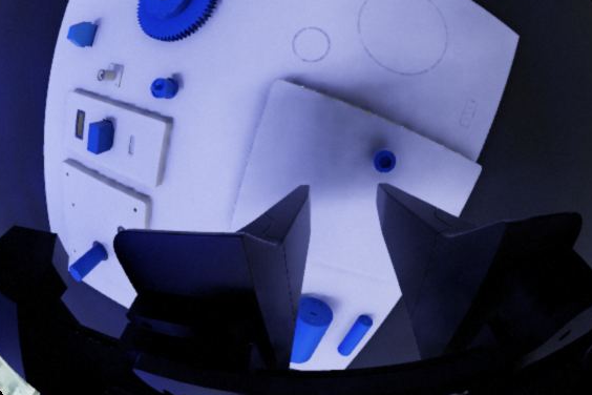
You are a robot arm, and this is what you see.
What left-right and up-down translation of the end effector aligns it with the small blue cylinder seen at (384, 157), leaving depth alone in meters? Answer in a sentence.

To face the small blue cylinder seen at (384, 157) head-on, the hand should translate 0.027 m to the right and 0.004 m up.

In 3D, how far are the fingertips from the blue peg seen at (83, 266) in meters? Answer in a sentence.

The gap from the gripper tips to the blue peg seen at (83, 266) is around 0.229 m.

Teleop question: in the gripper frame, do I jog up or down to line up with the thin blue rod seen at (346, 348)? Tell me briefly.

Go down.

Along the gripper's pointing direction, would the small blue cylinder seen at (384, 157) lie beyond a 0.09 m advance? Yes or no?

No.

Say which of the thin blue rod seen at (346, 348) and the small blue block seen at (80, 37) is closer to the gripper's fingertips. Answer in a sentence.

For the thin blue rod seen at (346, 348) versus the small blue block seen at (80, 37), the item nearer the tool tip is the thin blue rod.

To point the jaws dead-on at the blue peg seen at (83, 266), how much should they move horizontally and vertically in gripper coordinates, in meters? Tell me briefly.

It's 0.215 m to the left and 0.077 m down.

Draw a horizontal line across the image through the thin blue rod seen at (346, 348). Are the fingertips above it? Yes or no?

Yes.

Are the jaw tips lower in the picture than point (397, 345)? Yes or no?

No.

